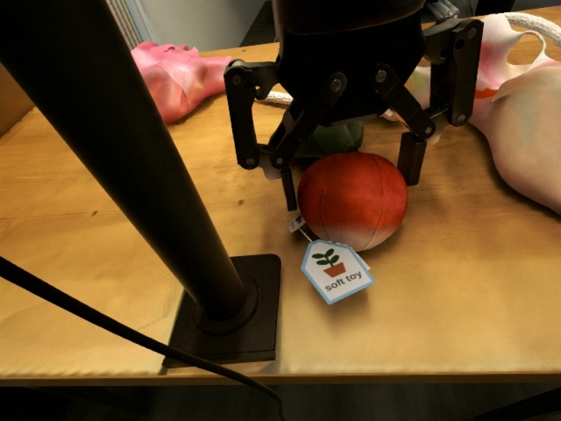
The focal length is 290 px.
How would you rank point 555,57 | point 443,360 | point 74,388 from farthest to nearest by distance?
1. point 74,388
2. point 555,57
3. point 443,360

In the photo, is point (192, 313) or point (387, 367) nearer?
point (387, 367)

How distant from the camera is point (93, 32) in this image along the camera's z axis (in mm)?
73

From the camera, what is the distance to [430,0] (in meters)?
0.68

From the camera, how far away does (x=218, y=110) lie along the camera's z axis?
1.359ft

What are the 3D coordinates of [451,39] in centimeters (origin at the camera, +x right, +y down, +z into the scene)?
(9.2, -9.2, 15.5)

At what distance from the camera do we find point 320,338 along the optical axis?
0.18 meters

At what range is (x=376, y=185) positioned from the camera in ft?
0.61

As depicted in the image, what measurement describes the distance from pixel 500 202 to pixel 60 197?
440 millimetres

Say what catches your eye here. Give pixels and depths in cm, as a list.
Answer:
- red plush toy [351,189]: 18.6 cm

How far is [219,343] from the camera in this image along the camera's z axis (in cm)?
18.3

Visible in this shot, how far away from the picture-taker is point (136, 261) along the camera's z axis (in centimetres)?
24.6

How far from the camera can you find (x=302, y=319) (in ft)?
0.64

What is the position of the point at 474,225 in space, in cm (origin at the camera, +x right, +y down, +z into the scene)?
(15.5, 1.2, 22.8)

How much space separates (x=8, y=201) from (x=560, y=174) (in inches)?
20.84

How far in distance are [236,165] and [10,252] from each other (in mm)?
232

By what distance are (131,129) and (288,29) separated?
0.313 feet

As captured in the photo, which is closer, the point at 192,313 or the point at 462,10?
the point at 192,313
